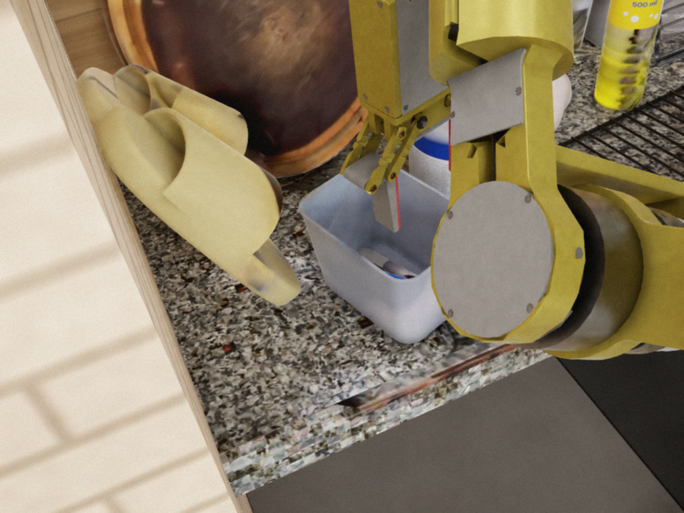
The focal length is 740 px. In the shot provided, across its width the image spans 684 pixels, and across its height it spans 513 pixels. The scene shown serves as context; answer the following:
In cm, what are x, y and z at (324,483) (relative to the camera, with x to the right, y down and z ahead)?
(-3.4, 45.1, 148.0)

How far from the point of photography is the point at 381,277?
2.165 feet

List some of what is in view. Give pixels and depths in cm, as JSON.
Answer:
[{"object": "black wire rack", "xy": [586, 132], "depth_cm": 91.2}, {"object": "pale yellow slipper", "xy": [186, 199], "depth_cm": 60.0}, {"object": "yellow dish soap bottle", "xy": [638, 29], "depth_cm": 87.1}]

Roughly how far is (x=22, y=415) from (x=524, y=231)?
26.4cm

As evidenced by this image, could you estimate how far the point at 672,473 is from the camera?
1425 mm

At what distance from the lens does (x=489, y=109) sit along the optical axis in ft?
1.10

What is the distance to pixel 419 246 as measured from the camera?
782 mm

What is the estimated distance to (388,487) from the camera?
146.1cm

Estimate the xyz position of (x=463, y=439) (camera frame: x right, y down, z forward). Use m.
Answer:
(0.249, 0.373, 1.518)

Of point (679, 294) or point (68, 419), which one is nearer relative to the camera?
point (679, 294)

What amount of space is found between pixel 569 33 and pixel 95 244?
0.23 metres

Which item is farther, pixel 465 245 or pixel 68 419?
pixel 68 419

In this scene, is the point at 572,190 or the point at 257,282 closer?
the point at 572,190

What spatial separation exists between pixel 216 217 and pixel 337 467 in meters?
0.99

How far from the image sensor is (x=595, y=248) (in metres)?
0.32

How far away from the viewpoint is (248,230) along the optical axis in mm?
650

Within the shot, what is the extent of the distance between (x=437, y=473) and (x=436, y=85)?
1.10 metres

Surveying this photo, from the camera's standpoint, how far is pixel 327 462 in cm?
151.1
